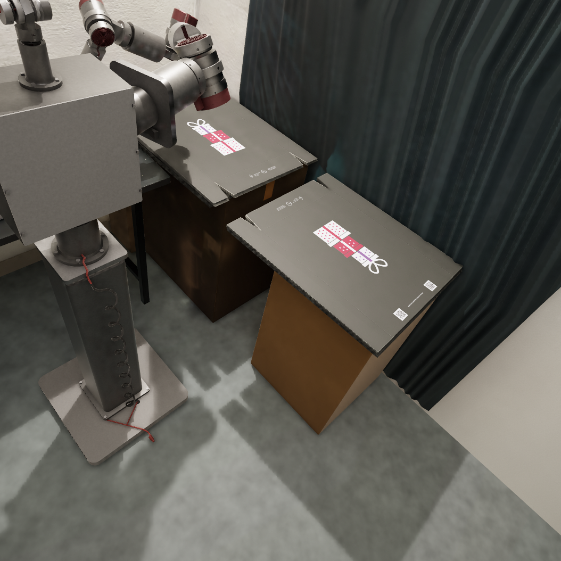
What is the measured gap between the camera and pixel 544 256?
1.22 metres

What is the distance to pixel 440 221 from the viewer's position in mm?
1399

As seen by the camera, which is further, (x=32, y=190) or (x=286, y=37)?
(x=286, y=37)

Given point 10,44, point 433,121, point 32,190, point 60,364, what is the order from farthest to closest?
point 60,364 > point 10,44 > point 433,121 > point 32,190

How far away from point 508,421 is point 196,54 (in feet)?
5.25

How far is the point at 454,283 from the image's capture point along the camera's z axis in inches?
57.69

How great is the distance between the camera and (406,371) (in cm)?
184.7

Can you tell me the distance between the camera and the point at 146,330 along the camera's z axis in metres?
1.89

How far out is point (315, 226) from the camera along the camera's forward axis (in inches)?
55.28

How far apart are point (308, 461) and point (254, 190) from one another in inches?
41.51

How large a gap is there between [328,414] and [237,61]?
1.46 m

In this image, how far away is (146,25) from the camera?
65.89 inches

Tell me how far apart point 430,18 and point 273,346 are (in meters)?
1.17

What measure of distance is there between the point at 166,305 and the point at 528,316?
4.824 feet

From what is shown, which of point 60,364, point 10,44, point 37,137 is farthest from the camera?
point 60,364

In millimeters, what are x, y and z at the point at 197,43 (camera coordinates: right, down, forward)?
(-199, -567, 1005)

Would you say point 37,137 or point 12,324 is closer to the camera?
point 37,137

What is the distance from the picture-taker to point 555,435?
4.799 ft

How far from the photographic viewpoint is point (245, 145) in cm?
160.9

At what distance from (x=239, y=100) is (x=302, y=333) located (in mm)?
1073

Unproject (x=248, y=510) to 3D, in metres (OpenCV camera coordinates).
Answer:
(-0.113, 0.814, 1.496)

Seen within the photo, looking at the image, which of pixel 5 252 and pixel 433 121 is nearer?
pixel 433 121

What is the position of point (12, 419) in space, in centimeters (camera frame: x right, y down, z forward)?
(-98.9, 51.1, 154.4)
